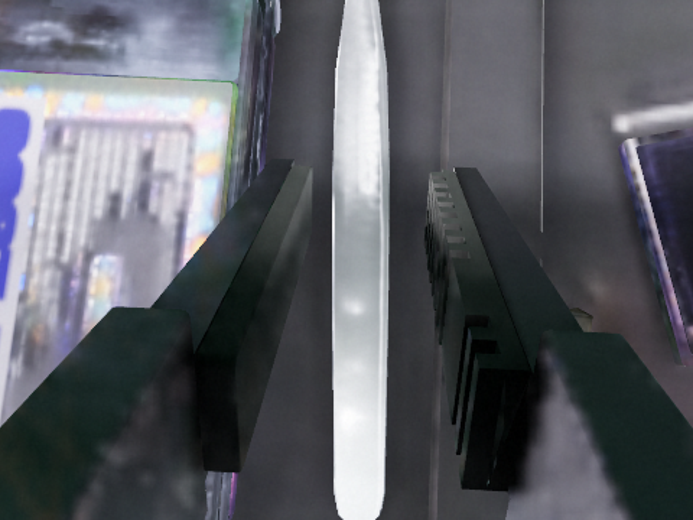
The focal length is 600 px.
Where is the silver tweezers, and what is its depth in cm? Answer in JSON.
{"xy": [368, 286], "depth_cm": 12.6}
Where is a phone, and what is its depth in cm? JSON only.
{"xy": [260, 130], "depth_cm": 12.4}
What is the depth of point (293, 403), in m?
0.128
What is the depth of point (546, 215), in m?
0.133
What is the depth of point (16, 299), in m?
0.110
